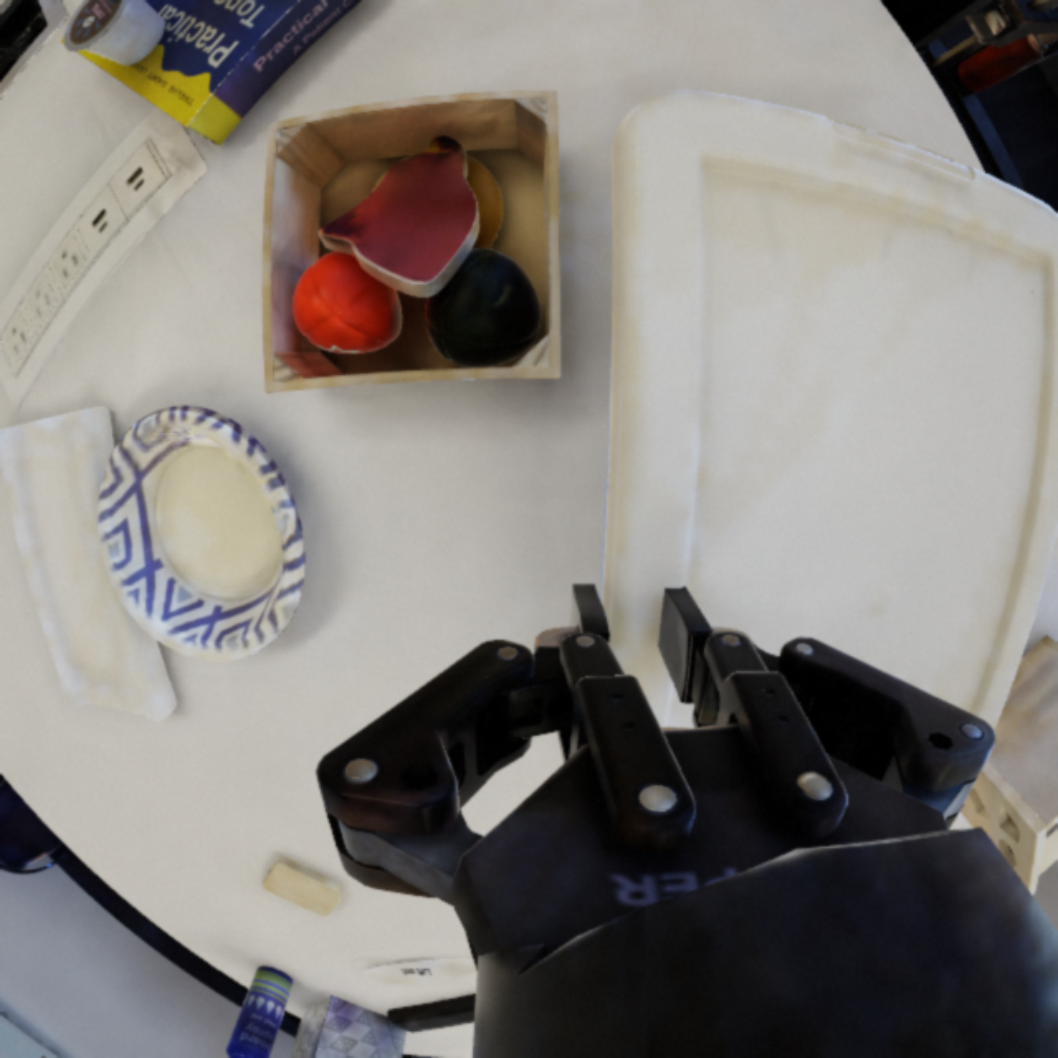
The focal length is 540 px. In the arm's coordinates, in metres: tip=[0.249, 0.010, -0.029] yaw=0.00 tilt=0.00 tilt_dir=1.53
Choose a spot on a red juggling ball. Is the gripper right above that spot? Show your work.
Red juggling ball: at (334, 314)
Going straight down, the gripper lands at: (618, 589)
Error right in the picture ≈ -0.118 m
Error up in the picture ≈ 0.101 m
Picture right, in the arm's axes = (cos(yaw), sin(yaw)) = (cos(0.00), sin(0.00)) = (1.000, 0.000)
Picture up, in the arm's axes = (-sin(yaw), cos(yaw)) = (0.000, 1.000)
Move = error right * picture right + error up * picture up = -0.118 * (1.000, 0.000) + 0.101 * (0.000, 1.000) = (-0.118, 0.101) m
Target = tip + move = (0.249, 0.010) + (-0.118, 0.101) = (0.131, 0.111) m
Distance to move = sqrt((-0.118)^2 + 0.101^2) = 0.155 m
Lined up (within 0.02 m)? 0.155 >= 0.02, so no
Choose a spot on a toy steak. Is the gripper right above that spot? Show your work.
Toy steak: at (407, 220)
Going straight down, the gripper lands at: (618, 589)
Error right in the picture ≈ -0.087 m
Error up in the picture ≈ 0.143 m
Picture right, in the arm's axes = (cos(yaw), sin(yaw)) = (cos(0.00), sin(0.00)) = (1.000, 0.000)
Picture up, in the arm's axes = (-sin(yaw), cos(yaw)) = (0.000, 1.000)
Move = error right * picture right + error up * picture up = -0.087 * (1.000, 0.000) + 0.143 * (0.000, 1.000) = (-0.087, 0.143) m
Target = tip + move = (0.249, 0.010) + (-0.087, 0.143) = (0.162, 0.153) m
Distance to move = sqrt((-0.087)^2 + 0.143^2) = 0.167 m
Lined up (within 0.02 m)? 0.167 >= 0.02, so no
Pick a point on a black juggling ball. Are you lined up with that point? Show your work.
Black juggling ball: at (500, 311)
Going straight down, the gripper lands at: (618, 589)
Error right in the picture ≈ -0.046 m
Error up in the picture ≈ 0.100 m
Picture right, in the arm's axes = (cos(yaw), sin(yaw)) = (cos(0.00), sin(0.00)) = (1.000, 0.000)
Picture up, in the arm's axes = (-sin(yaw), cos(yaw)) = (0.000, 1.000)
Move = error right * picture right + error up * picture up = -0.046 * (1.000, 0.000) + 0.100 * (0.000, 1.000) = (-0.046, 0.100) m
Target = tip + move = (0.249, 0.010) + (-0.046, 0.100) = (0.203, 0.110) m
Distance to move = sqrt((-0.046)^2 + 0.100^2) = 0.110 m
Lined up (within 0.02 m)? 0.110 >= 0.02, so no
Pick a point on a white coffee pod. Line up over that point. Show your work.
White coffee pod: at (136, 53)
Going straight down, the gripper lands at: (618, 589)
Error right in the picture ≈ -0.262 m
Error up in the picture ≈ 0.284 m
Picture right, in the arm's axes = (cos(yaw), sin(yaw)) = (cos(0.00), sin(0.00)) = (1.000, 0.000)
Picture up, in the arm's axes = (-sin(yaw), cos(yaw)) = (0.000, 1.000)
Move = error right * picture right + error up * picture up = -0.262 * (1.000, 0.000) + 0.284 * (0.000, 1.000) = (-0.262, 0.284) m
Target = tip + move = (0.249, 0.010) + (-0.262, 0.284) = (-0.013, 0.294) m
Distance to move = sqrt((-0.262)^2 + 0.284^2) = 0.386 m
Lined up before the move (within 0.02 m)? 0.386 >= 0.02, so no
